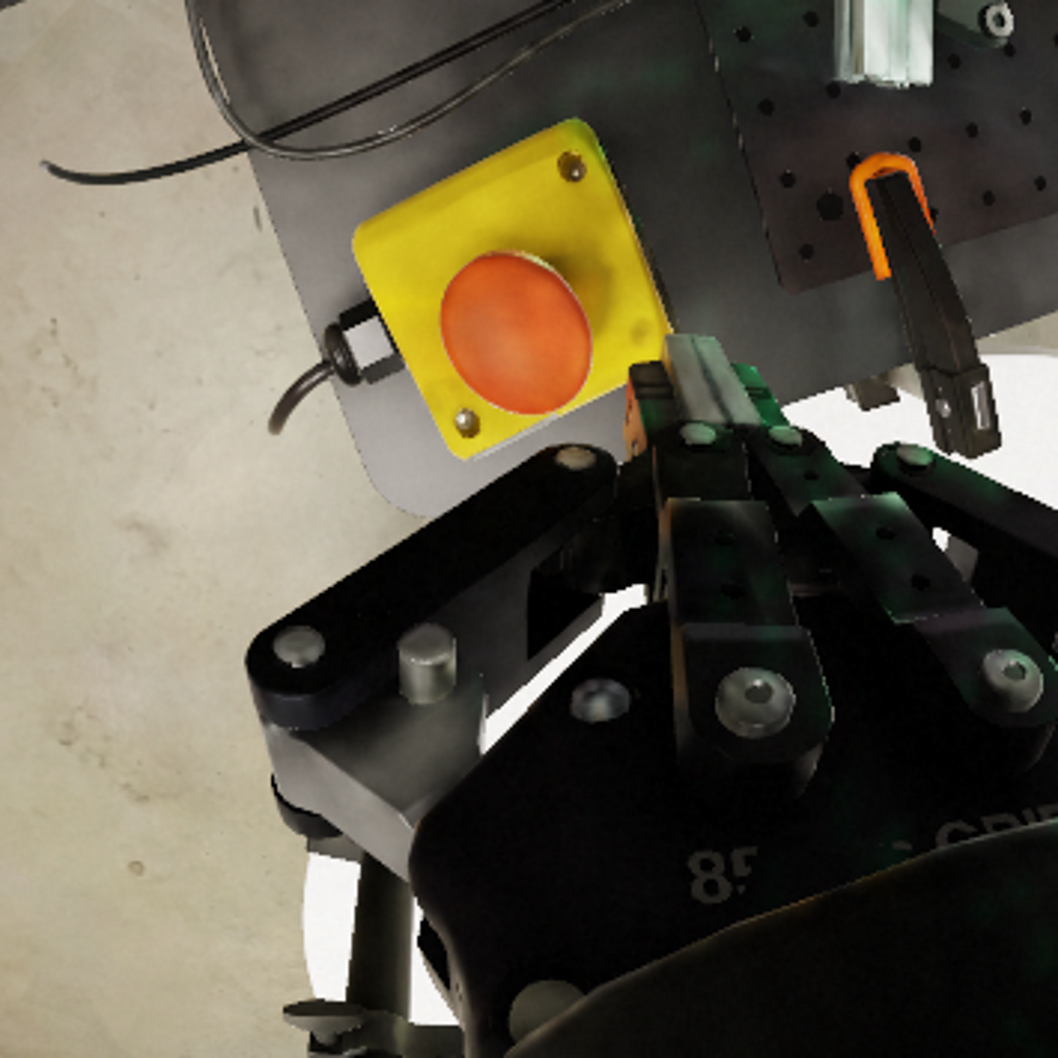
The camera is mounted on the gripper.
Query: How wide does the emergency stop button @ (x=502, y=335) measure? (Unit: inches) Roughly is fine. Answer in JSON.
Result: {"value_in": 3}
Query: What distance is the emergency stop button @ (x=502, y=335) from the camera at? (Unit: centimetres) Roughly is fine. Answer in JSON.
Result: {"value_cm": 20}
